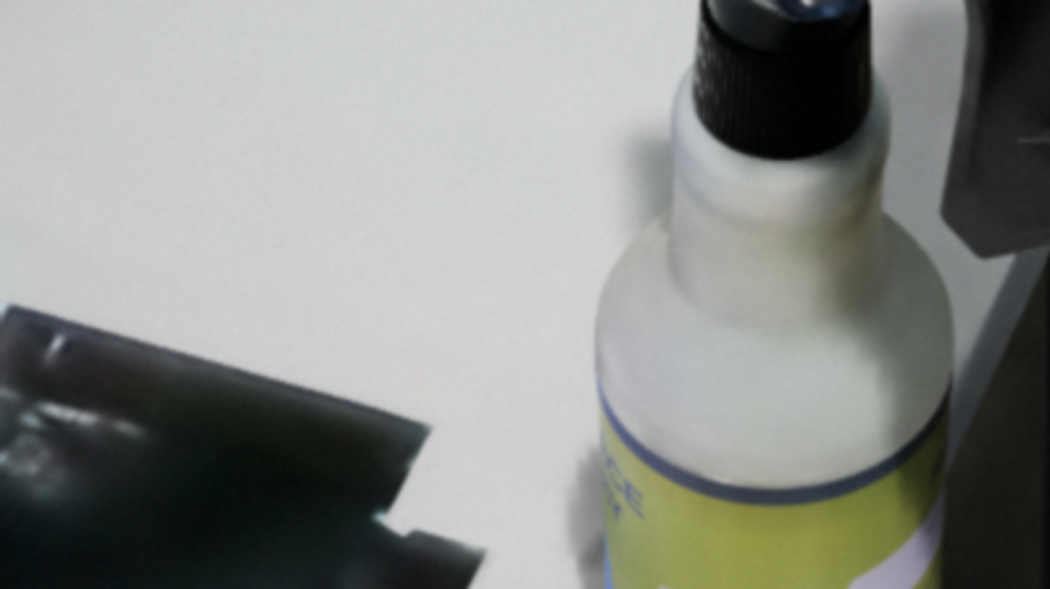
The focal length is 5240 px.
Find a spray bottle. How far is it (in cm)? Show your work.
Pixel: (775, 343)
Edge pixels: (597, 378), (951, 378)
Size in the image = 951 − 597 = 354 px
Real size ≈ 6.9 cm
Depth = focal length × real size ÷ size in the image = 5240 × 6.9 ÷ 354 = 102.1 cm
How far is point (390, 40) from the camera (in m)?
1.242
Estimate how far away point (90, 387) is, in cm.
116.7
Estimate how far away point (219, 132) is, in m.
1.221
